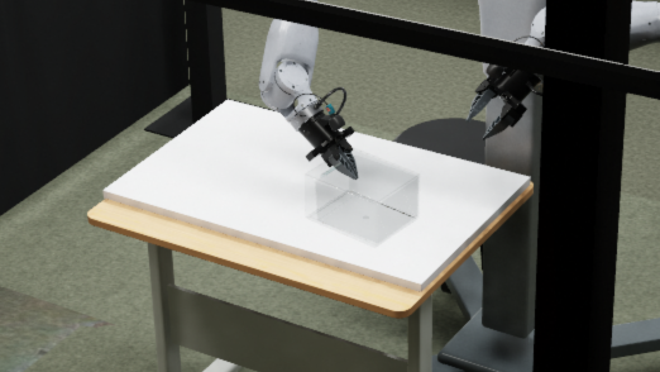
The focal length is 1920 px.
Edge to edge, the clear plastic box at (367, 217) spans 0.9 feet.
